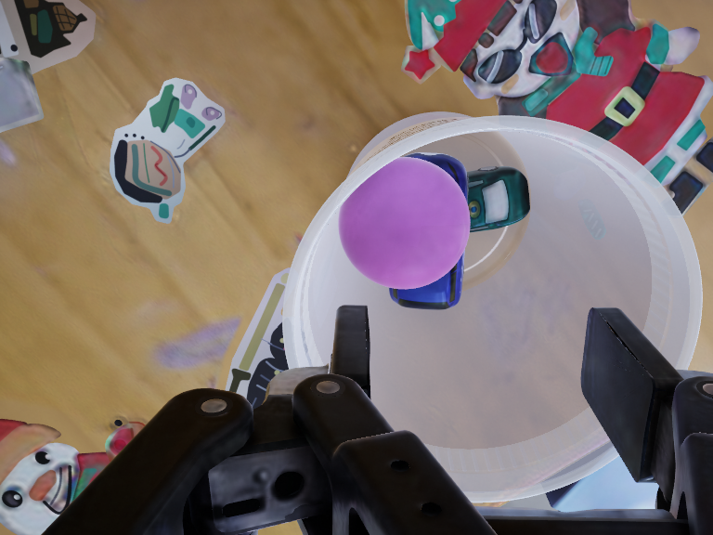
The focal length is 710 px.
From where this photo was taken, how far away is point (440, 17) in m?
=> ~0.303 m
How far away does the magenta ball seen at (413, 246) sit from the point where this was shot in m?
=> ~0.245 m
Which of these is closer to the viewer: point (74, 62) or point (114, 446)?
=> point (74, 62)
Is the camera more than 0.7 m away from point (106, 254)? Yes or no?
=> no
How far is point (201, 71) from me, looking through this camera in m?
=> ~0.310 m
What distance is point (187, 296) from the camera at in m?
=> ~0.344 m
